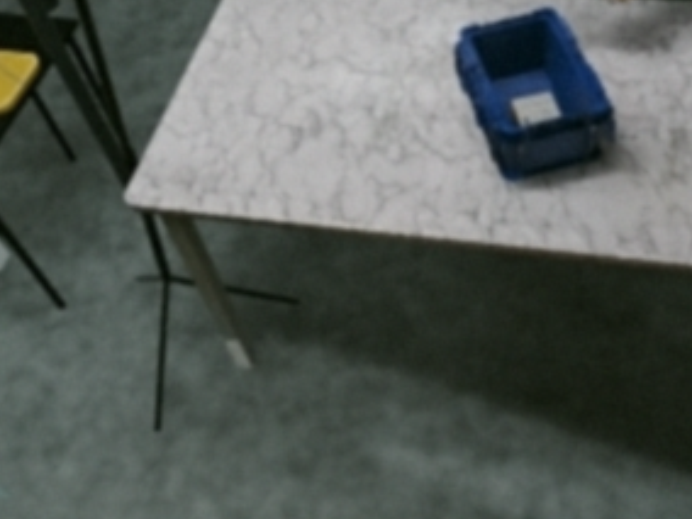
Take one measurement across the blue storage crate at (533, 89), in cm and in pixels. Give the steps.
Actual size ≈ 32.2 cm
Opposite edges: (502, 19), (567, 167)
Apparent size = √((567 - 502)² + (167 - 19)²) = 162 px
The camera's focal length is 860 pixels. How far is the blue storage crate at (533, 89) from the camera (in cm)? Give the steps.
Depth = focal length × actual size / apparent size = 860 × 32.2 / 162 = 170.9 cm
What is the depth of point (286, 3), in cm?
202.4
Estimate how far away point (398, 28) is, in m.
1.93
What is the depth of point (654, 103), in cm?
170.5
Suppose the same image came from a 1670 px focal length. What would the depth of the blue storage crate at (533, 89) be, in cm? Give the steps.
Depth = focal length × actual size / apparent size = 1670 × 32.2 / 162 = 331.9 cm
